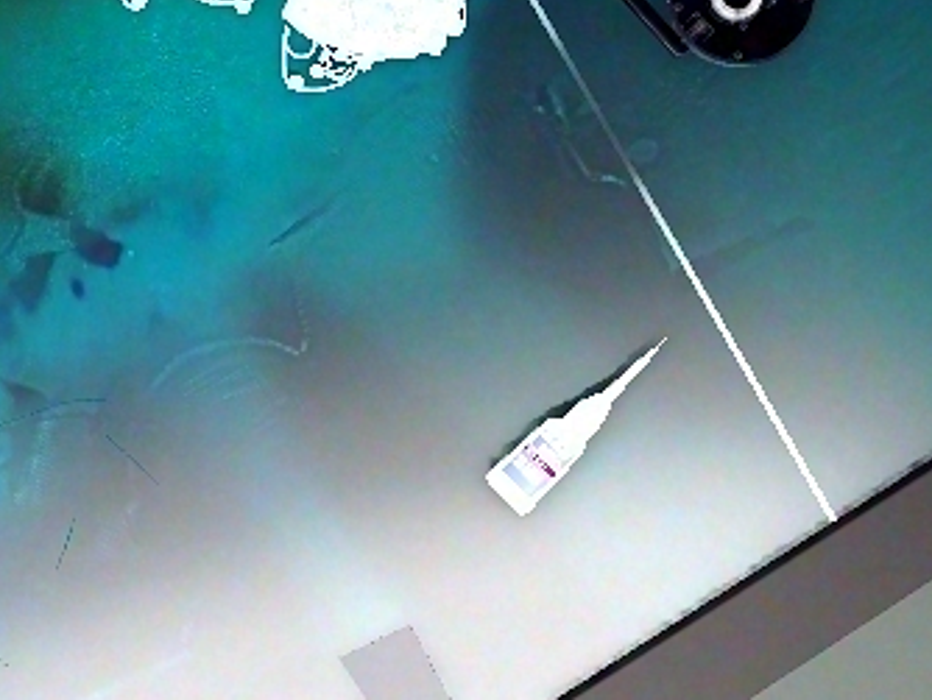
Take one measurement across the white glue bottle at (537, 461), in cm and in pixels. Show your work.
Actual size ≈ 10.6 cm
Opposite edges: (502, 497), (602, 397)
Apparent size = √((602 - 502)² + (497 - 397)²) = 141 px
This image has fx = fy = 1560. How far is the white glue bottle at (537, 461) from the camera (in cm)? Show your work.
Depth = focal length × actual size / apparent size = 1560 × 10.6 / 141 = 117.3 cm
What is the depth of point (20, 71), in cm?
117.6
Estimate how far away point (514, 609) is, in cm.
119.8
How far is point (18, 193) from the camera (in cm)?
117.0
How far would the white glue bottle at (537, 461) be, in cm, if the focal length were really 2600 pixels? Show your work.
Depth = focal length × actual size / apparent size = 2600 × 10.6 / 141 = 195.5 cm
